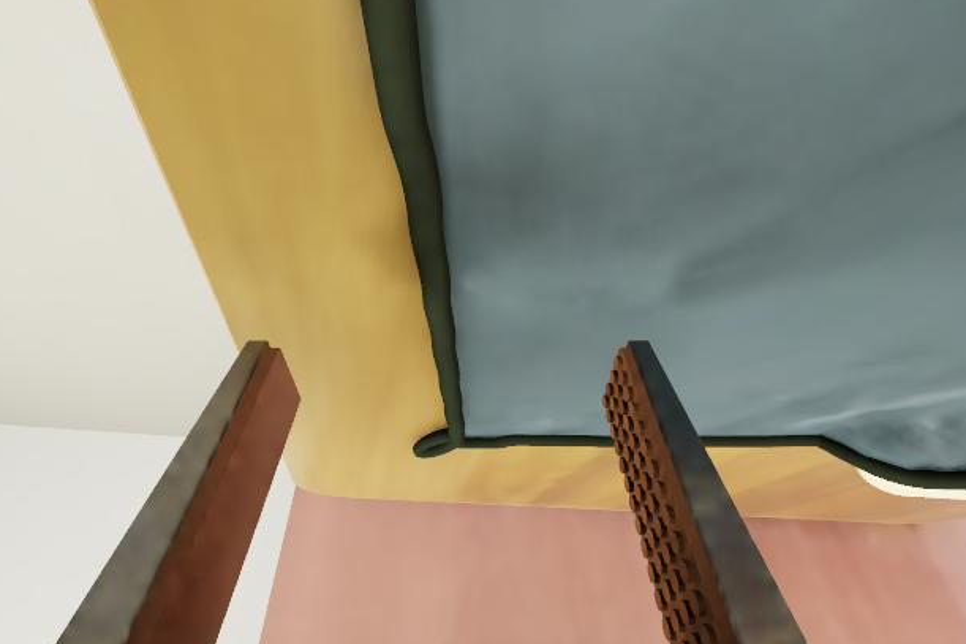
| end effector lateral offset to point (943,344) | 6.1in right. |
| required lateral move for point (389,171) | Left. |
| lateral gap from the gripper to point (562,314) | 1.2in right. |
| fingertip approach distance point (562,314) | 0.5in. |
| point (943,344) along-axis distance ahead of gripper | 0.6in. |
